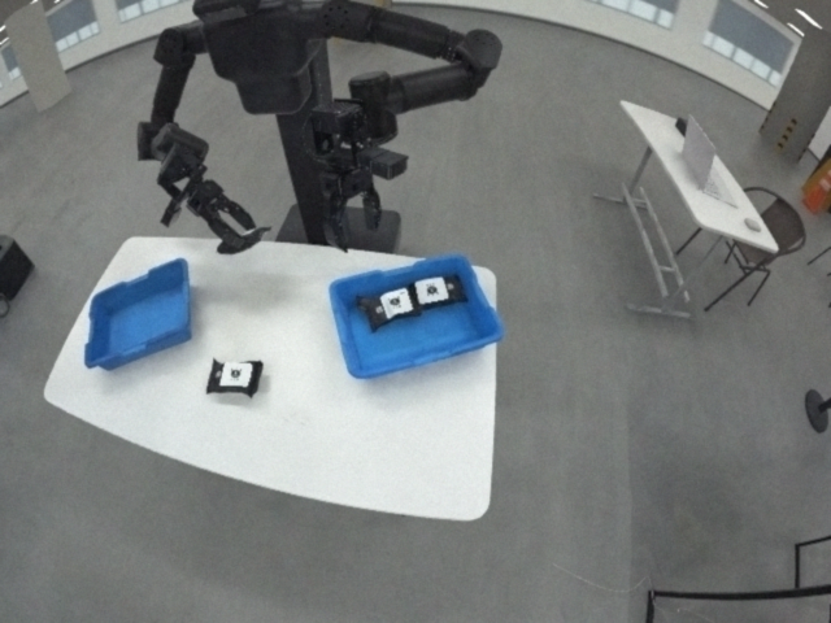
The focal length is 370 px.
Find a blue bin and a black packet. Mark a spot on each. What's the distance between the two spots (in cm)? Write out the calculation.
Blue bin: at (129, 318), depth ≈ 79.3 cm
Black packet: at (435, 297), depth ≈ 82.2 cm
Difference in the image plane ≈ 81.6 cm
Depth difference = 82.2 - 79.3 = 2.9 cm
Straight-line distance = sqrt(difference in the image plane^2 + depth difference^2) = sqrt(81.6^2 + 2.9^2) = 81.7 cm
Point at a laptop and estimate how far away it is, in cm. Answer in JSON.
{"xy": [703, 168], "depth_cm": 125.5}
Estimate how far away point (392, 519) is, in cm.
122.8
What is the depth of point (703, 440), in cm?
138.2
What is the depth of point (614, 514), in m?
1.222
